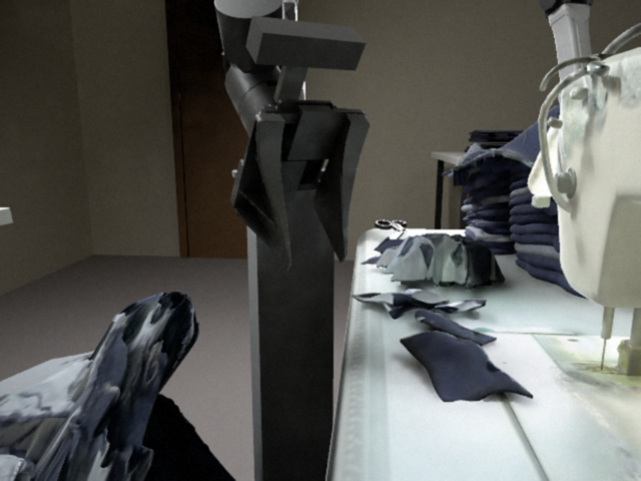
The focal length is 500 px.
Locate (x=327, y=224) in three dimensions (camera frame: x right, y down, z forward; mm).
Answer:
(6, -14, 454)

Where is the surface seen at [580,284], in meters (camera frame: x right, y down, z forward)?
(0.181, 0.030, 0.347)

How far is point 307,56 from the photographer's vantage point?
15.36 inches

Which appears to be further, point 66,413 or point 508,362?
point 66,413

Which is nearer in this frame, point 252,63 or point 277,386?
point 252,63

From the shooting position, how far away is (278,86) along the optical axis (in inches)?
16.78

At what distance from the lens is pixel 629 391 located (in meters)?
0.349

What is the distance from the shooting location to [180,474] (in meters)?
0.973

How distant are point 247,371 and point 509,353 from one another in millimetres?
1812

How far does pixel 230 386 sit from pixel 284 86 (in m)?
1.736

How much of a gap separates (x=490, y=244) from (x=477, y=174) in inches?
5.53

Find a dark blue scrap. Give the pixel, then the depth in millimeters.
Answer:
(473, 374), 356 millimeters

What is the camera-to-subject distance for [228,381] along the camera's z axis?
2015 millimetres

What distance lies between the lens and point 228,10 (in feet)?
1.326

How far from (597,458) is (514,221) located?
1.462 ft

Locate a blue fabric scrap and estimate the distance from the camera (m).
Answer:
(426,317), 0.463 m

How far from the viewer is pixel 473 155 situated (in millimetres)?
768

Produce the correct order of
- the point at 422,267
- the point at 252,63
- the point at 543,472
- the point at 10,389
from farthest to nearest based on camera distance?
the point at 10,389
the point at 422,267
the point at 252,63
the point at 543,472

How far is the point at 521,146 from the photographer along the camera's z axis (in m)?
0.571
